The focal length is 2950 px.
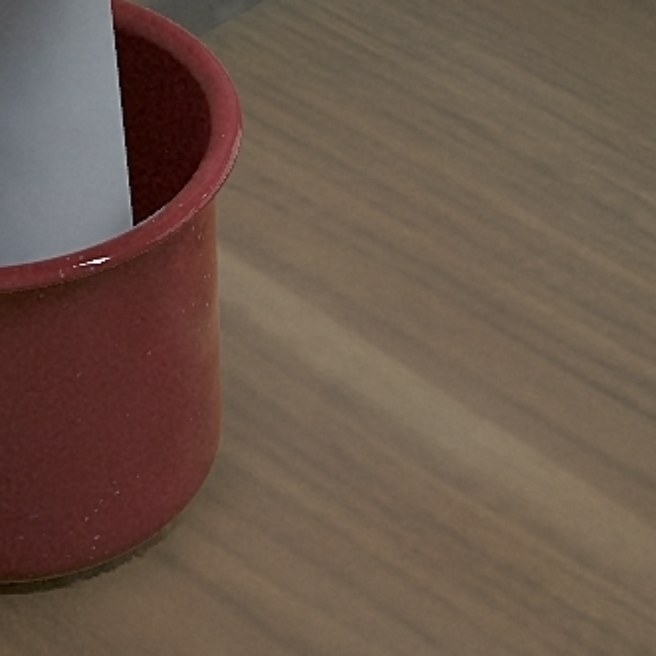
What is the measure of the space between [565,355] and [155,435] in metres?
0.103

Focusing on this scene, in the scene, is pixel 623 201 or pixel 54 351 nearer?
pixel 54 351

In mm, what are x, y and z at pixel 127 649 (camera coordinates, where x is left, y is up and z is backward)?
(36, -58, -536)

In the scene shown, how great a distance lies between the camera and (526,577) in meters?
0.550

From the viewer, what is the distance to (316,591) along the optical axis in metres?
0.548

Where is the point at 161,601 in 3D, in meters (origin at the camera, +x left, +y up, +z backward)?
(0.031, -0.051, -0.546)

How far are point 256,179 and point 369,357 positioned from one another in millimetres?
65

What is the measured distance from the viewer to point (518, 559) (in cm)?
55.4

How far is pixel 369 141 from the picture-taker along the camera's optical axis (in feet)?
2.149

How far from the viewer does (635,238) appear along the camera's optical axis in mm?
628

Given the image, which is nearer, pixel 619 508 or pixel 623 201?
pixel 619 508

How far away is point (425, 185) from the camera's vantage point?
643 mm

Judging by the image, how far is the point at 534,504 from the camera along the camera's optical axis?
0.566 metres

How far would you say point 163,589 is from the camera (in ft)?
1.798

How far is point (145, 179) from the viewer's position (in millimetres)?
571

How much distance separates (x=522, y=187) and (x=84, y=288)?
0.538 feet

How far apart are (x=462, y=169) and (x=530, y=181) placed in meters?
0.015

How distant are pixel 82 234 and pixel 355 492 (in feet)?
0.245

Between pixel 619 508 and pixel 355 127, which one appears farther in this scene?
pixel 355 127

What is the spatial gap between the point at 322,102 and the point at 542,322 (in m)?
0.090

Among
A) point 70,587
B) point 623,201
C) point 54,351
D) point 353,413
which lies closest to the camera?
point 54,351

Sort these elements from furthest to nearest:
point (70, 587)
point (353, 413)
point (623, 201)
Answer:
1. point (623, 201)
2. point (353, 413)
3. point (70, 587)

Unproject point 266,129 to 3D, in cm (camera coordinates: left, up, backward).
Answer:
(1.4, 4.4, -65.8)
